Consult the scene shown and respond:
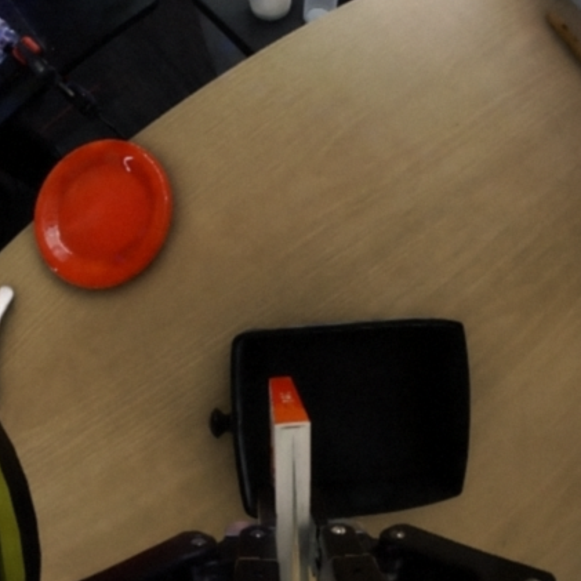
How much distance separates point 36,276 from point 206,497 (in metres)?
0.253

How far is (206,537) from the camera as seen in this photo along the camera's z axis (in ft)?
0.375

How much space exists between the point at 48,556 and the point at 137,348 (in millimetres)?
253

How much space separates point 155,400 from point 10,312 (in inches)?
6.57

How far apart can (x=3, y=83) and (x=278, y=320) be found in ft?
1.470

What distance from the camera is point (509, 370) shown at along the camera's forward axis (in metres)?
0.348

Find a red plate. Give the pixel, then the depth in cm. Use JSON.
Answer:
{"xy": [120, 231], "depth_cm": 34.5}

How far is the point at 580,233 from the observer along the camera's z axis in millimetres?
358

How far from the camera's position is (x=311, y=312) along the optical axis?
0.348m

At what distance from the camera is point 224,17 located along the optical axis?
592 mm

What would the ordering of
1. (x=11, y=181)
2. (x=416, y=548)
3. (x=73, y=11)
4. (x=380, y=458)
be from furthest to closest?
(x=11, y=181) → (x=73, y=11) → (x=380, y=458) → (x=416, y=548)

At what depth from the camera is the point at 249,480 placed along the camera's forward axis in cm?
32.5

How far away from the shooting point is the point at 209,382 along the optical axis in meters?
0.342

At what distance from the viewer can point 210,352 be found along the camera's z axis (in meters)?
0.344

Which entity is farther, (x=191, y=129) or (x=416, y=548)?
(x=191, y=129)

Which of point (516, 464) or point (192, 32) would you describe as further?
point (192, 32)

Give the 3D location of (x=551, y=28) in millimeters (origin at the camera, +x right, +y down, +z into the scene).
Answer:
(315, -307, 373)

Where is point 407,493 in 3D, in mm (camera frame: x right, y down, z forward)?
(92, 155, 295)
